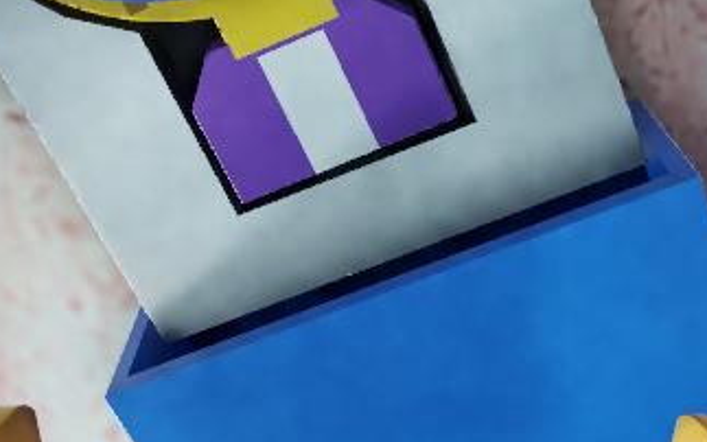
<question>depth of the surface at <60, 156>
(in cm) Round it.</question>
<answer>13 centimetres</answer>
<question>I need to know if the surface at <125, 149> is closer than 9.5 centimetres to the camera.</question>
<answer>Nope</answer>
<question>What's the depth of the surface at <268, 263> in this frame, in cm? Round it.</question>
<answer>14 centimetres</answer>
